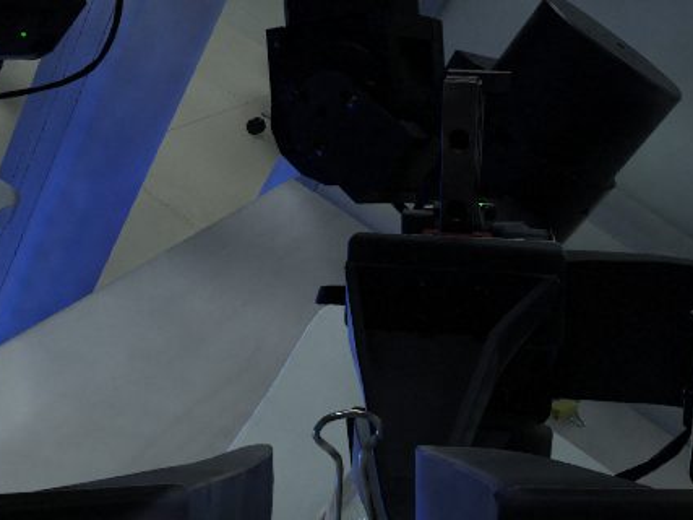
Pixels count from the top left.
In the real scene, the binder clip near (364,470) and the spot at (666,348) are separated by 133 millimetres, point to point.
The estimated distance from the spot at (185,366) to the spot at (382,361) is 361 millimetres.
The camera is separated from the spot at (124,390) by 542 millimetres.
Seen from the camera, the binder clip near (364,470) lies at a depth of 188 millimetres.
